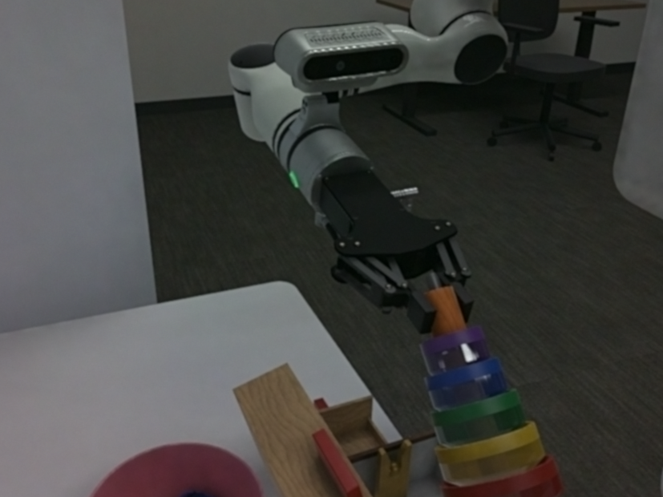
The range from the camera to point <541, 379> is 200.3 cm.
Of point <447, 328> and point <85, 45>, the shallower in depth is point <447, 328>.
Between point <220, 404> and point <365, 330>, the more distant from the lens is point <365, 330>.
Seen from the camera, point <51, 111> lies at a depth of 81.5 cm.
